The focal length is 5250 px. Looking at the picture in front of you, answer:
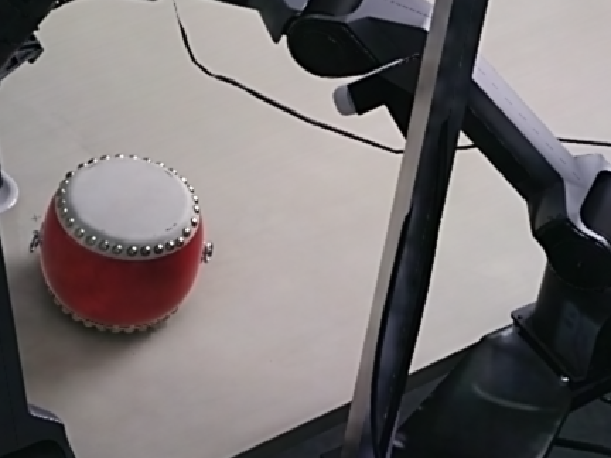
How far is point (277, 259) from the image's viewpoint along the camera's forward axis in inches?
180.30

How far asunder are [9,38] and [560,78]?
1.913 feet

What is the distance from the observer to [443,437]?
441.8cm

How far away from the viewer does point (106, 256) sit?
4.417 metres

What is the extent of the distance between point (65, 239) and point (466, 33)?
0.577m

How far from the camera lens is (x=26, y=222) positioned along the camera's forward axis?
14.994 feet

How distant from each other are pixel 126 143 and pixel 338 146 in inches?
7.54

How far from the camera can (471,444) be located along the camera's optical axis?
4416 millimetres

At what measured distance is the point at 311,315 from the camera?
4535 millimetres

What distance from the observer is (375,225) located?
4628 mm

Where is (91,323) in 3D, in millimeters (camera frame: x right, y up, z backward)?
(-183, -80, -4477)

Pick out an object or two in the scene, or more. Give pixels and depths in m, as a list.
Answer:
- red drum [116, 250]: 4.412 m

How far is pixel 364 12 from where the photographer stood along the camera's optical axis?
433.7 centimetres

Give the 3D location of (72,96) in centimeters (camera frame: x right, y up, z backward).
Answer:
(-20.8, 11.8, -469.5)

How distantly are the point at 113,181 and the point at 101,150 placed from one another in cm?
18.9
